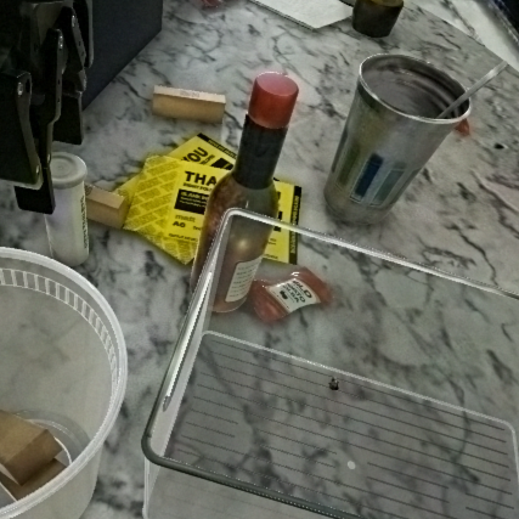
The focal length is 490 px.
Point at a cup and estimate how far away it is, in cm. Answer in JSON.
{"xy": [393, 117], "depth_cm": 37.2}
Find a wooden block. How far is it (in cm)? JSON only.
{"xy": [114, 215], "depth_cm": 40.3}
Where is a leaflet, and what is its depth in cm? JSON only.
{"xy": [195, 150], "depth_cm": 49.4}
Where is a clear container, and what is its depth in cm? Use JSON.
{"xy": [421, 444], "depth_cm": 34.7}
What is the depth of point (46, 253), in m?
0.391
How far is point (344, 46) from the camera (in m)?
0.683
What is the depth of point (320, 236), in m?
0.271
